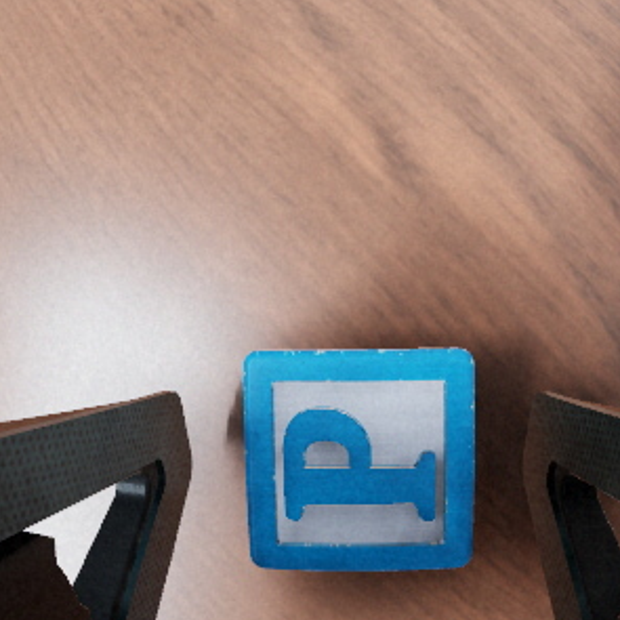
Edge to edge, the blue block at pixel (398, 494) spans three centimetres.
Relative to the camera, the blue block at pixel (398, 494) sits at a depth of six centimetres.
